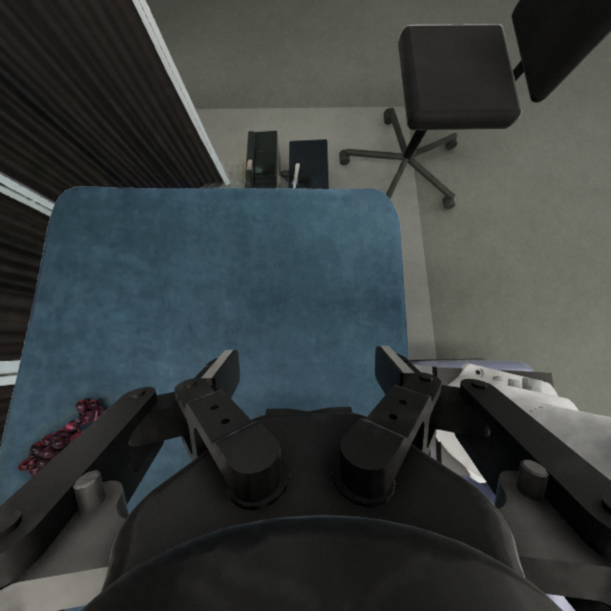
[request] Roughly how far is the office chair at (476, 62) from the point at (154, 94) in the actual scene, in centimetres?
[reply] Looks like 115.8 centimetres.
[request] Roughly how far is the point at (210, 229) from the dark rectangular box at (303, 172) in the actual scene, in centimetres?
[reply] Looks like 86.5 centimetres.
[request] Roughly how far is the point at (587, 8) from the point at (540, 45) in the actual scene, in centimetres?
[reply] Looks like 12.9 centimetres.
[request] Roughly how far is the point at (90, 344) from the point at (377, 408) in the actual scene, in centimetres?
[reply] Looks like 54.9 centimetres.
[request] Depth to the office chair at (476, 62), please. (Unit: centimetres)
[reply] 85.7 centimetres from the camera.
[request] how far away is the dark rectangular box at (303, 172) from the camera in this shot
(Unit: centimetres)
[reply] It's roughly 114.9 centimetres from the lens.
